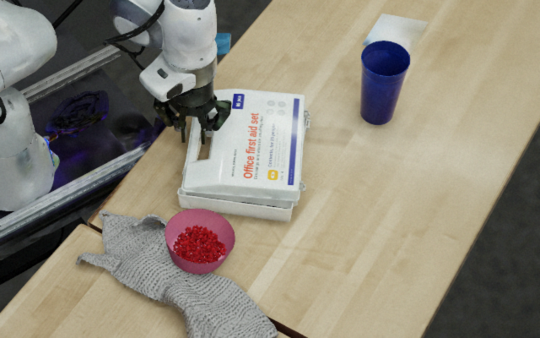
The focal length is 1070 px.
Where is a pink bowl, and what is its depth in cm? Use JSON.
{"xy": [222, 225], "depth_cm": 183.9}
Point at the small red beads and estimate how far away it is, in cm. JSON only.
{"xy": [203, 237], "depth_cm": 184.3}
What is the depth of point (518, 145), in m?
2.005
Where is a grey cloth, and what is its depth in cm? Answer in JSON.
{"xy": [160, 276], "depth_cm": 178.0}
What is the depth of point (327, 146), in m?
1.990
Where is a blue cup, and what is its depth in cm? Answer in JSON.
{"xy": [382, 89], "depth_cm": 193.0}
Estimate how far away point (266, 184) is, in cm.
184.7
